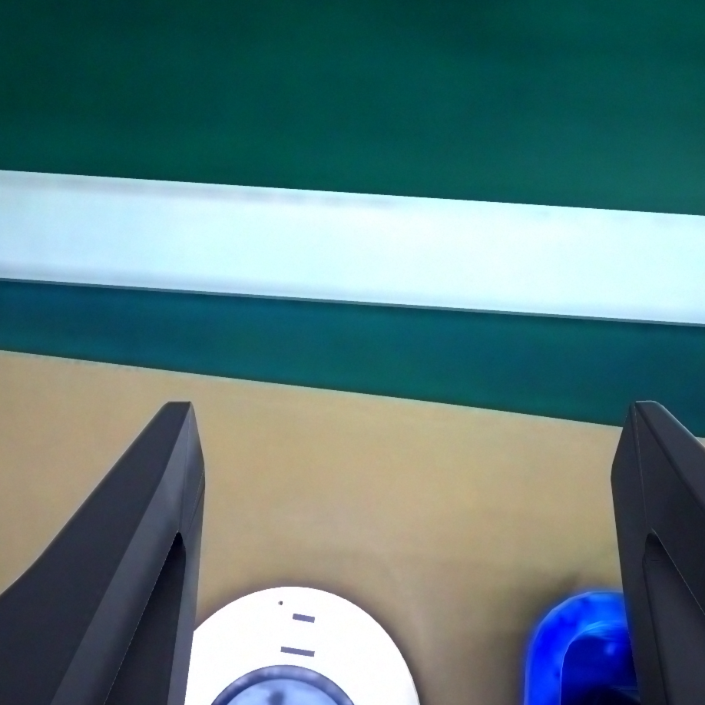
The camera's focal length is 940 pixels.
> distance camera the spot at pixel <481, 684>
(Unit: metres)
0.257 metres
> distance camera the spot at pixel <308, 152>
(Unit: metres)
0.308 metres
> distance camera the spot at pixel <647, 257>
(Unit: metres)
0.291 metres
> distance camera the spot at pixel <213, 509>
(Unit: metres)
0.271 metres
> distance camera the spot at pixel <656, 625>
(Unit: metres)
0.100 metres
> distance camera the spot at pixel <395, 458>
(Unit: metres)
0.275 metres
